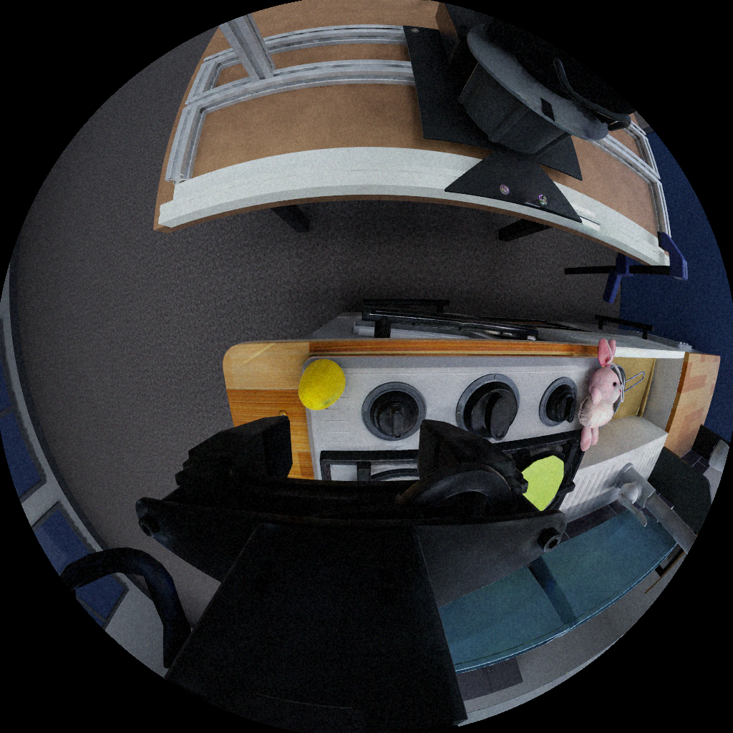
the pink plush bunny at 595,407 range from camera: 0.167m.
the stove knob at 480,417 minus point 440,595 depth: 0.142m.
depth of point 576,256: 0.636m.
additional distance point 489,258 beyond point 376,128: 0.509m.
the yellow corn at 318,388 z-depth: 0.149m.
